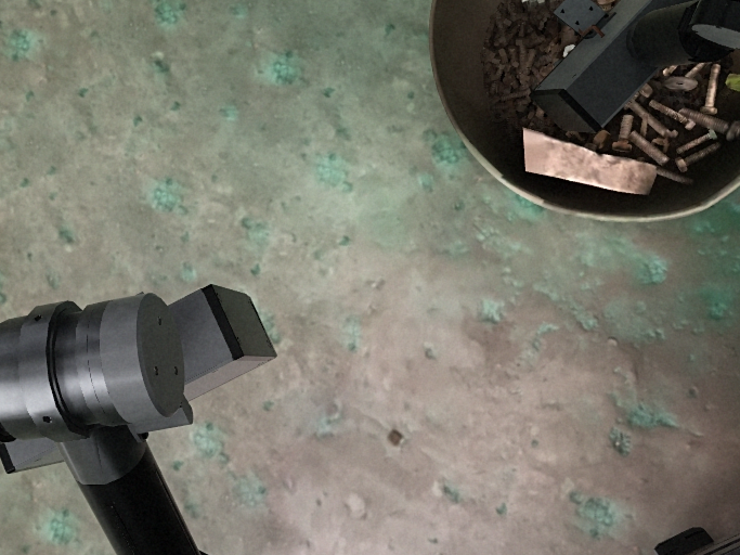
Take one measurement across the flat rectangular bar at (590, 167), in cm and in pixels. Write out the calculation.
True size ≈ 12.4 cm
Endpoints: (524, 149), (652, 184)
Size in the image = √((652 − 524)² + (184 − 149)²) = 133 px
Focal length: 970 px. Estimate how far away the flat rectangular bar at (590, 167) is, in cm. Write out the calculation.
Distance from the camera = focal length × true size / size in the image = 970 × 12.4 / 133 = 90.4 cm
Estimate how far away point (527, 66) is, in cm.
95.1
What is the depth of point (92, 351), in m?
0.37
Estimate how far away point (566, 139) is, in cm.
95.1
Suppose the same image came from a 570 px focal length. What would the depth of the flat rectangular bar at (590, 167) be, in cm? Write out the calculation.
Distance from the camera = focal length × true size / size in the image = 570 × 12.4 / 133 = 53.1 cm
